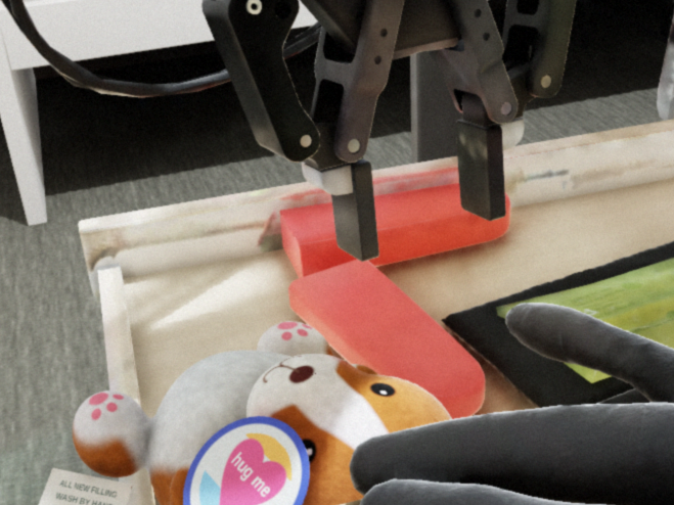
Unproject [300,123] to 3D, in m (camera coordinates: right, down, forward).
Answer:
(-0.012, -0.043, 0.312)

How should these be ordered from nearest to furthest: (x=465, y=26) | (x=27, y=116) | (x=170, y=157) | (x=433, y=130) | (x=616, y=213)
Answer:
(x=465, y=26) → (x=616, y=213) → (x=433, y=130) → (x=27, y=116) → (x=170, y=157)

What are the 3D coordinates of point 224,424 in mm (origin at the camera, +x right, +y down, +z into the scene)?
(-34, 53, 287)

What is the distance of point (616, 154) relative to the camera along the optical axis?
0.52 meters

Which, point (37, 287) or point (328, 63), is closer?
point (328, 63)

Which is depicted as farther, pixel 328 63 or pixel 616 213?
pixel 616 213

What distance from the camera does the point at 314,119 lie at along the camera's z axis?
33.6cm

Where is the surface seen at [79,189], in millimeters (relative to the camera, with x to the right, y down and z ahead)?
(-584, -143, 2120)

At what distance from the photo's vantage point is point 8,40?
5.872 feet

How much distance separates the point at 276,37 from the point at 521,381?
164mm

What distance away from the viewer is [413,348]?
379 mm

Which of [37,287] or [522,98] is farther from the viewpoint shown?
[37,287]

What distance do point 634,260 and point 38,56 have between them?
160.4 centimetres

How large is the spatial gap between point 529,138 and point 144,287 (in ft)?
6.12

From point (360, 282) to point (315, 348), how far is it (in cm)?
8.6

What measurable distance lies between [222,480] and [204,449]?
0.040 feet

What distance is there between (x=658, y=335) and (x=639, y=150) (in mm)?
171

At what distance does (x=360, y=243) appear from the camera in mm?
342

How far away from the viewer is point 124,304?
43.3 centimetres

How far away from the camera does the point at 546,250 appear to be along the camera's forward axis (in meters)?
0.47

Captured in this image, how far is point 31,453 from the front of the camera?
135.7 cm

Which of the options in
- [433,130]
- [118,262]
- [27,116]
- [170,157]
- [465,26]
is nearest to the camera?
[465,26]

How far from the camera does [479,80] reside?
341 mm
